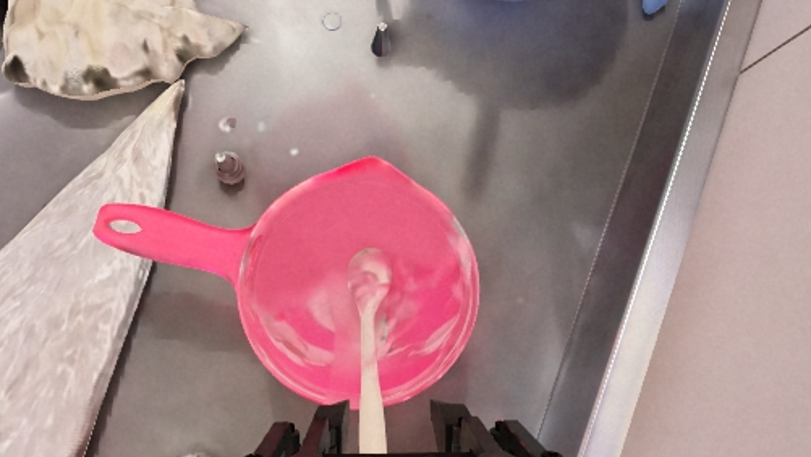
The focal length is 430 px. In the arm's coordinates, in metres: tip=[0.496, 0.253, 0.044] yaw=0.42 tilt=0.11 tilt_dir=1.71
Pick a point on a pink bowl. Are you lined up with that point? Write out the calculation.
Pink bowl: pixel (411, 230)
Where the gripper would land: (379, 377)
Error right in the picture ≈ 0.028 m
Error up in the picture ≈ 0.120 m
Picture right, in the arm's axes = (cos(yaw), sin(yaw)) = (cos(0.42), sin(0.42)) = (0.913, 0.408)
Picture up, in the arm's axes = (-sin(yaw), cos(yaw)) = (-0.408, 0.913)
Move = error right · picture right + error up · picture up = 0.028 · (0.913, 0.408) + 0.120 · (-0.408, 0.913) = (-0.023, 0.121) m
New position = tip + move = (0.496, 0.253) + (-0.023, 0.121) = (0.473, 0.374) m
Length of the move = √((-0.023)² + 0.121²) = 0.123 m
Lined up (within 0.02 m)? 0.123 ≥ 0.02, so no
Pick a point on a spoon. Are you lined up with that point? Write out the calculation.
Spoon: pixel (361, 279)
Where the gripper would land: (379, 377)
Error right in the picture ≈ -0.014 m
Error up in the picture ≈ 0.080 m
Picture right, in the arm's axes = (cos(yaw), sin(yaw)) = (cos(0.42), sin(0.42)) = (0.913, 0.408)
Picture up, in the arm's axes = (-sin(yaw), cos(yaw)) = (-0.408, 0.913)
Move = error right · picture right + error up · picture up = -0.014 · (0.913, 0.408) + 0.080 · (-0.408, 0.913) = (-0.045, 0.067) m
New position = tip + move = (0.496, 0.253) + (-0.045, 0.067) = (0.451, 0.320) m
Length of the move = √((-0.045)² + 0.067²) = 0.081 m
Lined up (within 0.02 m)? 0.081 ≥ 0.02, so no
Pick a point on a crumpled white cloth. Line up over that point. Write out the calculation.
Crumpled white cloth: pixel (144, 18)
Where the gripper would land: (379, 377)
Error right in the picture ≈ -0.199 m
Error up in the picture ≈ 0.303 m
Picture right, in the arm's axes = (cos(yaw), sin(yaw)) = (cos(0.42), sin(0.42)) = (0.913, 0.408)
Picture up, in the arm's axes = (-sin(yaw), cos(yaw)) = (-0.408, 0.913)
Move = error right · picture right + error up · picture up = -0.199 · (0.913, 0.408) + 0.303 · (-0.408, 0.913) = (-0.305, 0.195) m
New position = tip + move = (0.496, 0.253) + (-0.305, 0.195) = (0.191, 0.448) m
Length of the move = √((-0.305)² + 0.195²) = 0.362 m
Already lined up (within 0.02 m)? 0.362 ≥ 0.02, so no
